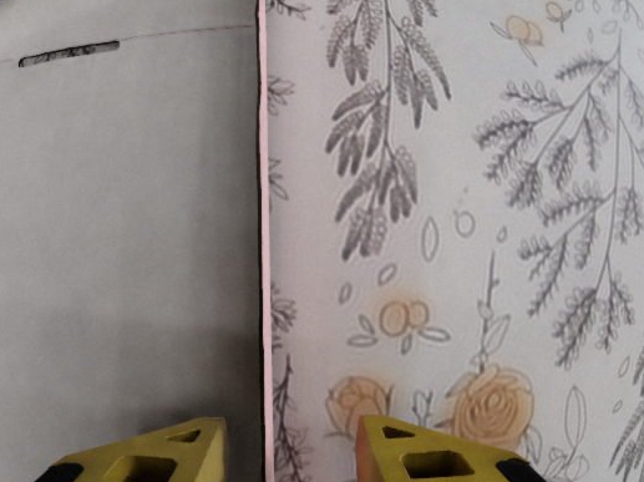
Please say distance from gripper finger tip until pixel (6,132).
12.1 cm
Please say distance from gripper finger tip until pixel (373,51).
10.4 cm
